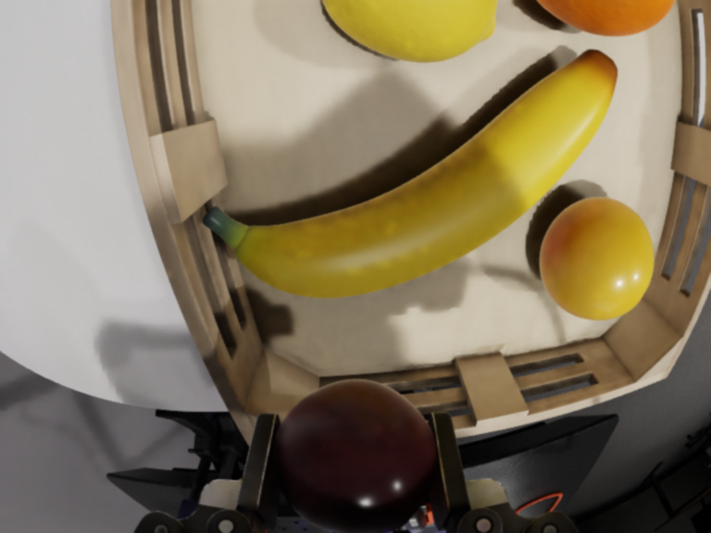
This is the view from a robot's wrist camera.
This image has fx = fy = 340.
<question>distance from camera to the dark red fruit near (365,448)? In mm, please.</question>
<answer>80mm</answer>
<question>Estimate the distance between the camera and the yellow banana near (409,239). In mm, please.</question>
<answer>119mm</answer>
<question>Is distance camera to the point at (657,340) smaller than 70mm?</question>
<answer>no</answer>
